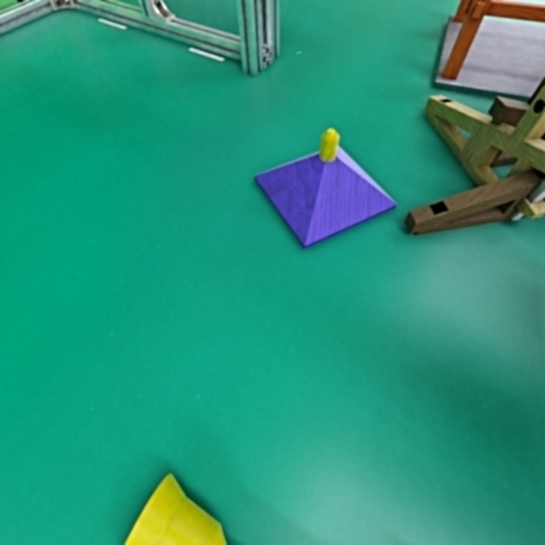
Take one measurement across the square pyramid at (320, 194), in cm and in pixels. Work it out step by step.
Real size ≈ 8.8 cm
Endpoints: (284, 221), (359, 166)
Size in the image = √((359 - 284)² + (221 - 166)²) = 93 px
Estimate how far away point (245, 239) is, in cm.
28.2
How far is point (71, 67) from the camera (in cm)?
44.3
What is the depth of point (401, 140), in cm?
34.7
